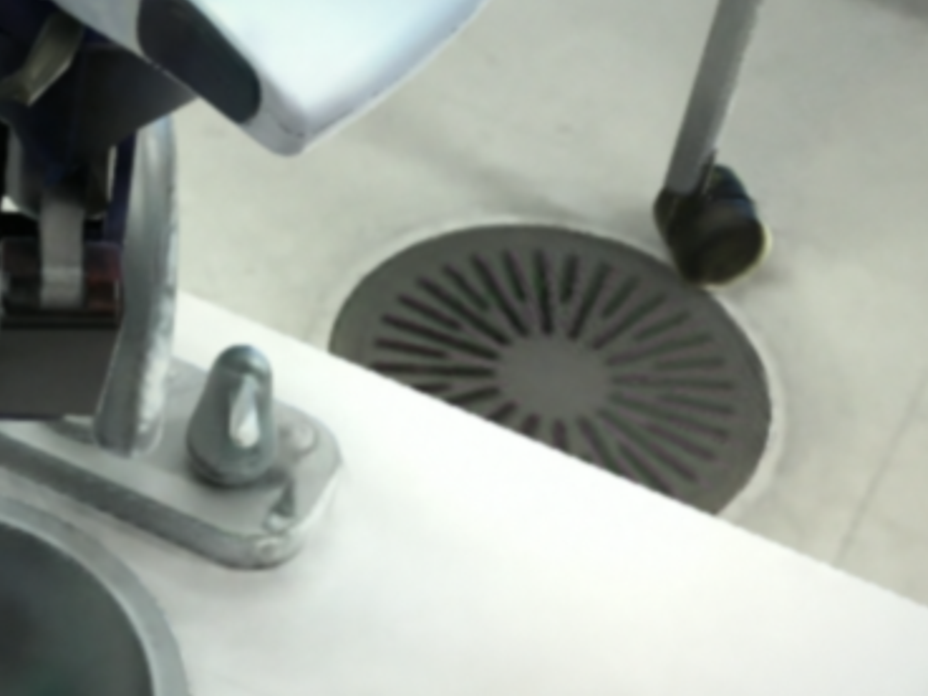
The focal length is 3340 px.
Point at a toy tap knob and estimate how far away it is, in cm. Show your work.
Location: (243, 382)
Opposite edges: (191, 414), (274, 414)
Size in the image = 274 - 191 = 83 px
Physical size ≈ 2.5 cm
Distance from the camera = focal length × physical size / size in the image = 3340 × 2.5 / 83 = 100.6 cm
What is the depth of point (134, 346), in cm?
88.0
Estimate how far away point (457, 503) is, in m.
1.026
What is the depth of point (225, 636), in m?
0.977
